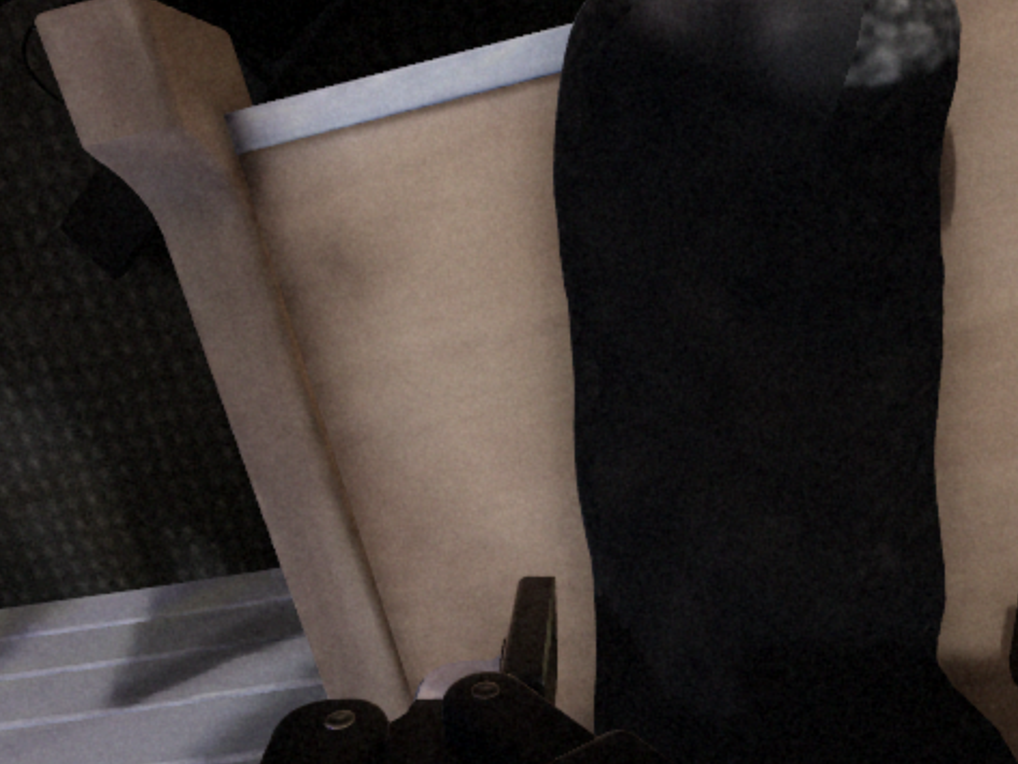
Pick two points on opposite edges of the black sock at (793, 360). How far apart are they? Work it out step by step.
Physical size ~ 7.1 cm
Edges: (574, 383), (942, 346)
Size in pixels = sqrt((942 - 574)**2 + (383 - 346)**2) = 370 px
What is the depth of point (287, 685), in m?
0.567
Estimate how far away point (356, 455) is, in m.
0.181
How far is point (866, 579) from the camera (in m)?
0.159
